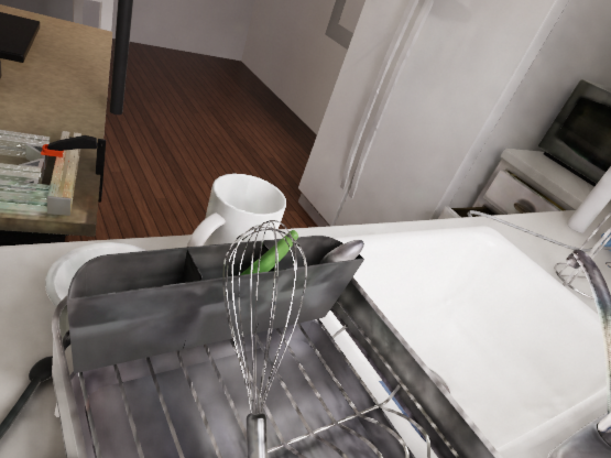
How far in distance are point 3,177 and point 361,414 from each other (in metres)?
0.77

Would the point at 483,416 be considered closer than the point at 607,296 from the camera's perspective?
No

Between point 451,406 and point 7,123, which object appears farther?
point 7,123

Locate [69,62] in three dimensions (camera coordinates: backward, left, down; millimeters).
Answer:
(-1397, 715, -505)

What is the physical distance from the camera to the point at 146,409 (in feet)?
1.47

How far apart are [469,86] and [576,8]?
0.39 m

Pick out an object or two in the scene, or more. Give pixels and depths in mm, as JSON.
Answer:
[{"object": "silver faucet", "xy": [601, 457], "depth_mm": 566}, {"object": "metal whisk", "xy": [254, 422], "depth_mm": 365}]

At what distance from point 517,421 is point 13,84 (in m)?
1.41

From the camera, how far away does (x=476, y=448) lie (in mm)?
418

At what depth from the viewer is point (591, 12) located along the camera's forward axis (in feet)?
5.10

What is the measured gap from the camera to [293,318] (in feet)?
1.76

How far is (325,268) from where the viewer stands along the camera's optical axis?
0.49m

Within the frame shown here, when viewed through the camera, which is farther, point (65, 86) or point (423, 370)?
point (65, 86)

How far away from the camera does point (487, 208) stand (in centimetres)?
183.8

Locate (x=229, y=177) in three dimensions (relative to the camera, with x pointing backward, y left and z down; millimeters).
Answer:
(-599, 100, -67)

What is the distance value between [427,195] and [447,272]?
0.90 m

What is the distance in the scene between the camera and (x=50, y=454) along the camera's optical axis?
400 mm

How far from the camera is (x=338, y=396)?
1.745 feet
